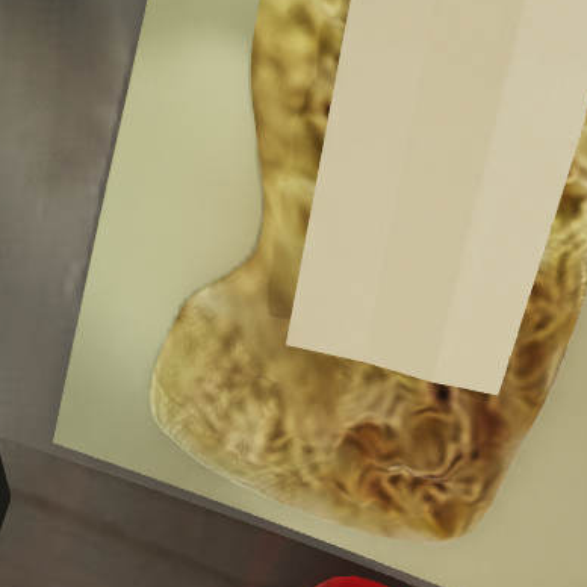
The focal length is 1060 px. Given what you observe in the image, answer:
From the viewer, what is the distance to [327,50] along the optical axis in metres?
0.205

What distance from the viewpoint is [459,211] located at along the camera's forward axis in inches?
8.18

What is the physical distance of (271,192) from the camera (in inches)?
8.98

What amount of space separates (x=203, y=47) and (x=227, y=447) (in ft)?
0.318

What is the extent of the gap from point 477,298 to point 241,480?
0.086 metres

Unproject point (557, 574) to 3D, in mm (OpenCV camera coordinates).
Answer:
(66, 70, 264)

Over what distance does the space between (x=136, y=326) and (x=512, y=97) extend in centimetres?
11.1

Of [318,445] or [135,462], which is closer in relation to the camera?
[318,445]

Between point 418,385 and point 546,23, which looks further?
point 418,385

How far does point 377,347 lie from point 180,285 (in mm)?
51

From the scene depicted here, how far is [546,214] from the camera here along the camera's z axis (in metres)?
0.205

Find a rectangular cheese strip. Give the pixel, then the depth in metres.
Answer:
[430,203], 0.209 metres

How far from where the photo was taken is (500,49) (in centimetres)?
19.0

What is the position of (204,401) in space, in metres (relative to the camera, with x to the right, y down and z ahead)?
(-0.021, 0.026, 0.255)

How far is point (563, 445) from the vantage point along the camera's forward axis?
0.245 metres

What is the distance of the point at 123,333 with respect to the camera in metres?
0.262

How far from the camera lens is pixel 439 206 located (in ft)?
0.684

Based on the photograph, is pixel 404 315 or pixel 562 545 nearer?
pixel 404 315
